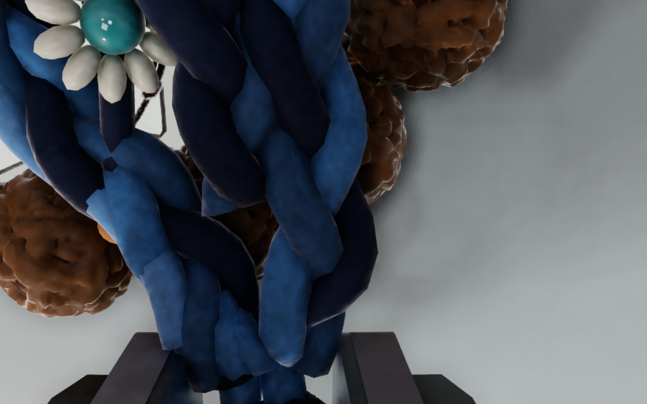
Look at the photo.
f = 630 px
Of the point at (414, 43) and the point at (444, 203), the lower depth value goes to the point at (414, 43).
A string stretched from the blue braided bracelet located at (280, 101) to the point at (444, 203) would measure 4.6 cm.
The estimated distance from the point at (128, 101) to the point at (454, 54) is 3.4 cm.
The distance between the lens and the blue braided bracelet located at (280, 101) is 5.6 cm.
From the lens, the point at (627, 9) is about 8.6 cm away.
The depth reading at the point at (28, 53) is 6.1 cm.
